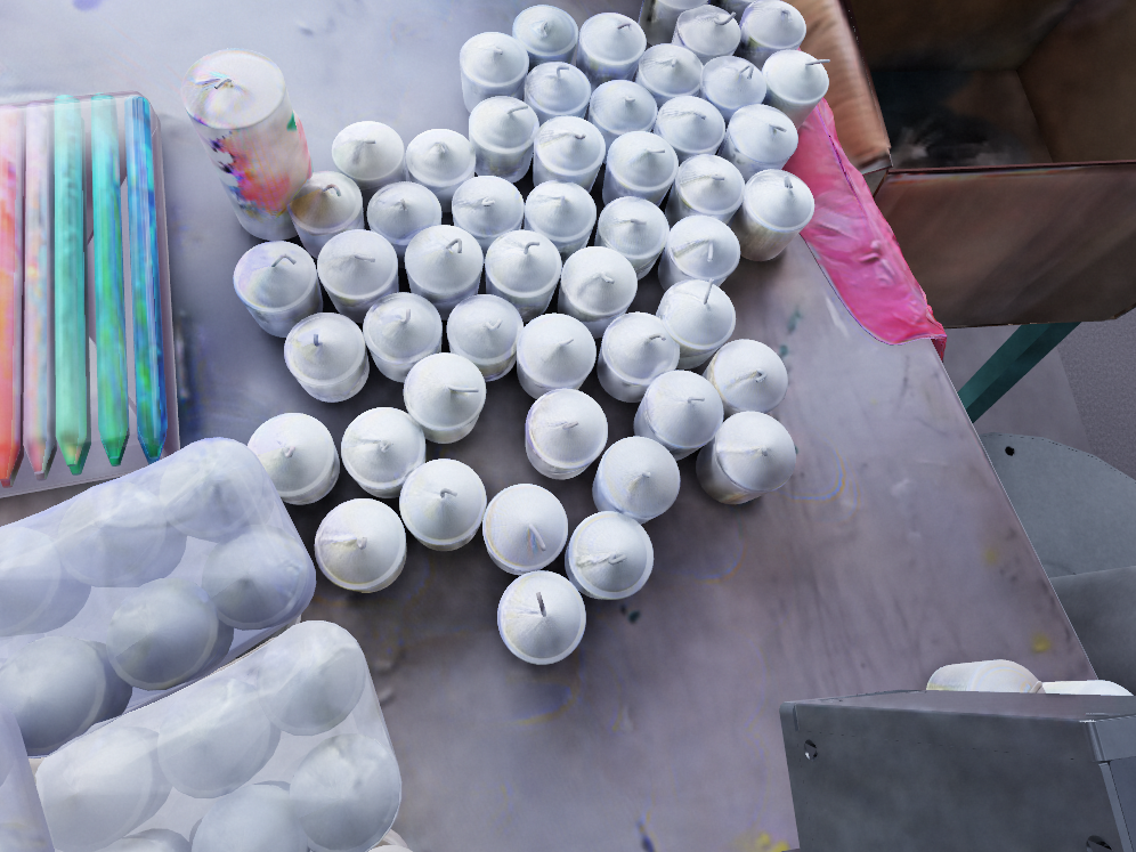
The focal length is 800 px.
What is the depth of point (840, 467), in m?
0.418
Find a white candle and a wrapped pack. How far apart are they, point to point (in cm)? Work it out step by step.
White candle: at (289, 284), depth ≈ 38.1 cm
Wrapped pack: at (114, 625), depth ≈ 27.1 cm
Offset in the image plane ≈ 12.6 cm
Depth offset = 38.1 − 27.1 = 11.0 cm
Distance = √(offset in the image plane² + depth offset²) = √(12.6² + 11.0²) = 16.7 cm
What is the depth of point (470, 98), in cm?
45.9
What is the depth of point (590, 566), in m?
0.347
